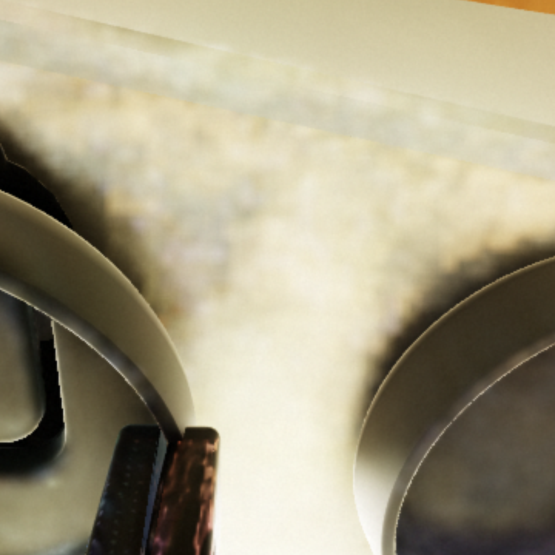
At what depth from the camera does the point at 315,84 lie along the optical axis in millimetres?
87

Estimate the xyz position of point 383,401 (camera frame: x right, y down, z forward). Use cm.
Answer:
(2.0, 2.4, 10.5)

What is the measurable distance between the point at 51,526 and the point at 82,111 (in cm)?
7.9

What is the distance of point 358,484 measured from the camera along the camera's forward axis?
0.363 feet

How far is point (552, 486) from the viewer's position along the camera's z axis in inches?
4.94

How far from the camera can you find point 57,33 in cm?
8.1

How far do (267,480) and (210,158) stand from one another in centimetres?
7.3

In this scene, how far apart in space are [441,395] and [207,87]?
63mm

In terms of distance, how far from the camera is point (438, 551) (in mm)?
129

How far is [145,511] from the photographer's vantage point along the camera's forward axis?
0.06m

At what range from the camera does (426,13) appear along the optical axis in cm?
1.9

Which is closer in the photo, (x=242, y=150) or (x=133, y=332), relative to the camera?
(x=133, y=332)

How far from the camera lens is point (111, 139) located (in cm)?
9.0

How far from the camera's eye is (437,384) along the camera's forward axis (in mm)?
94

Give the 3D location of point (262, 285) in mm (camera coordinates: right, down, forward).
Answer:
(-3, 2, 102)

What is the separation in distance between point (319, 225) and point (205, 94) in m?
0.03

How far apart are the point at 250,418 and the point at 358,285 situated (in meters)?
0.04

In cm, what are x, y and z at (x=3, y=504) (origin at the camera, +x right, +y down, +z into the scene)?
(-5.3, 4.4, 9.7)

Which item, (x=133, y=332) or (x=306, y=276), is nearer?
(x=133, y=332)
